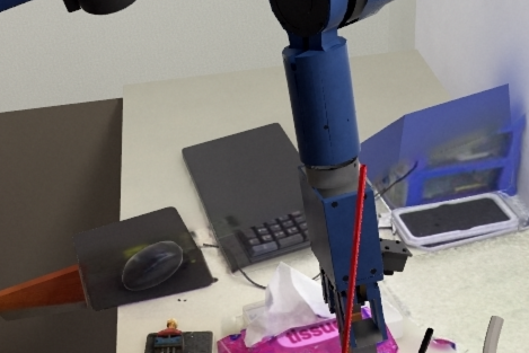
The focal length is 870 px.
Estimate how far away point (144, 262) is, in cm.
128.0
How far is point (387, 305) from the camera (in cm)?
113.7
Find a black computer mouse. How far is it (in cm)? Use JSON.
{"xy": [156, 268], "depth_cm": 127.8}
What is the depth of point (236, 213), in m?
1.389
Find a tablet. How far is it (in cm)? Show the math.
Location: (475, 215)
Opposite edges: (396, 234), (514, 210)
Size in the image = sqrt((514 - 396)**2 + (234 - 210)**2) = 120 px
Actual size ~ 18.4 cm
Depth = focal length * actual size / size in the image = 870 * 18.4 / 120 = 133.4 cm
